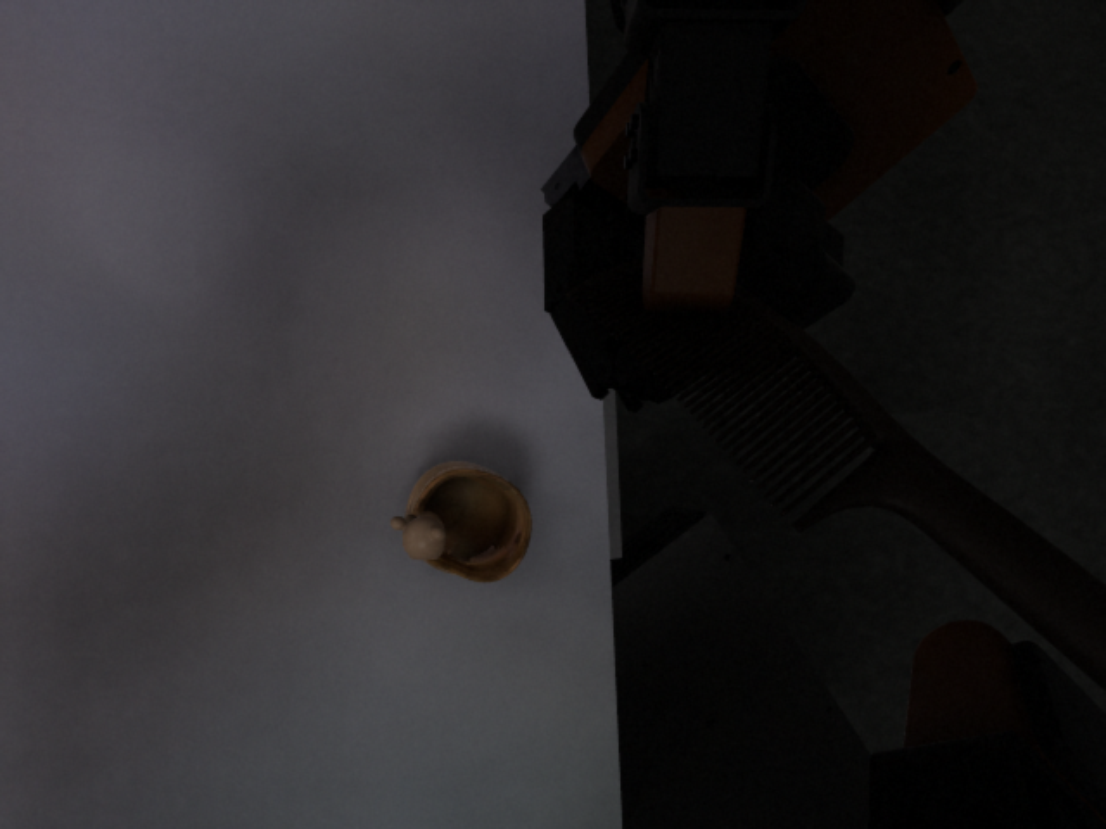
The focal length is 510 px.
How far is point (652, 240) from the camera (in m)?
0.146
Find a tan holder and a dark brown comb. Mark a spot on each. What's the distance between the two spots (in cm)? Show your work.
Tan holder: pixel (489, 518), depth ≈ 39.3 cm
Dark brown comb: pixel (966, 529), depth ≈ 11.3 cm
Difference across the image ≈ 15.0 cm
Depth difference = 39.3 - 11.3 = 28.0 cm
Total distance = √(difference across the image² + depth difference²) = √(15.0² + 28.0²) = 31.8 cm
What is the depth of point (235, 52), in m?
0.405
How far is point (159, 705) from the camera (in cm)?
35.0
